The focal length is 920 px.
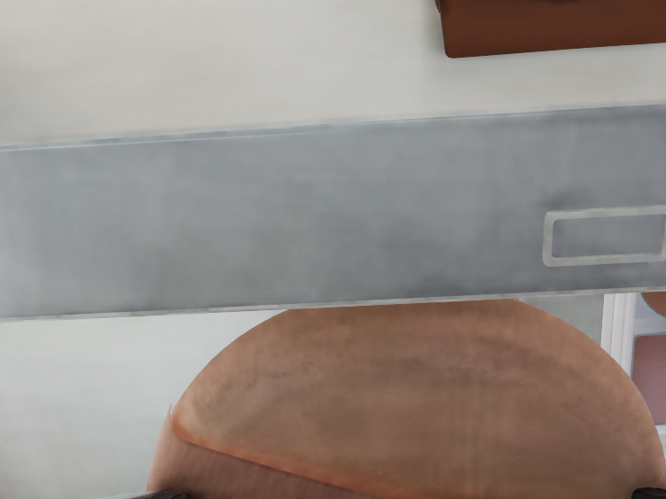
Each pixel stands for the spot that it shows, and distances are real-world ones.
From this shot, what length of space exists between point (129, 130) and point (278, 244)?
1.3 cm

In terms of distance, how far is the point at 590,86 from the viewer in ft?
0.204

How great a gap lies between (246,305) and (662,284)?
0.030m

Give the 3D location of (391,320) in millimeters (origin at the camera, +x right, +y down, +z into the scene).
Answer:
(6, 7, 87)

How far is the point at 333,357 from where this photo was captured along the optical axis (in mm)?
88

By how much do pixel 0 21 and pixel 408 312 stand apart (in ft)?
0.160

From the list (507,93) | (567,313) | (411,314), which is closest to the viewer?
(507,93)

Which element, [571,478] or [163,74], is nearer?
[163,74]

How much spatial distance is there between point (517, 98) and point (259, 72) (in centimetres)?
2.0

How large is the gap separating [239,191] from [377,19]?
0.086 feet

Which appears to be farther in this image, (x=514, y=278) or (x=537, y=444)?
(x=537, y=444)

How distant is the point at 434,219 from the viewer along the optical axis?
0.064m

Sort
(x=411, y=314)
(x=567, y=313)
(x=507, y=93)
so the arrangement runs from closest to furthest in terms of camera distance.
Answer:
(x=507, y=93)
(x=411, y=314)
(x=567, y=313)

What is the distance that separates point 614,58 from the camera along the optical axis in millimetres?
67

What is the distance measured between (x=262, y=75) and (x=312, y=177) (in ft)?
0.038

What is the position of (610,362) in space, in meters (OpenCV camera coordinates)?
(0.028, 0.012, 0.093)

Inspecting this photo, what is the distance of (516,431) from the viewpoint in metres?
0.092

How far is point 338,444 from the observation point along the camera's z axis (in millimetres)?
94

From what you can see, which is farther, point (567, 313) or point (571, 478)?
point (567, 313)

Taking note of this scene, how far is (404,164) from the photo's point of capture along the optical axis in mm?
62

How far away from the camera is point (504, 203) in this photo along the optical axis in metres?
0.063

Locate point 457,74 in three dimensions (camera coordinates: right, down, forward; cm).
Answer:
(0.9, -1.3, 6.7)

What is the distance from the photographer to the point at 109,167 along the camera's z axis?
0.205ft
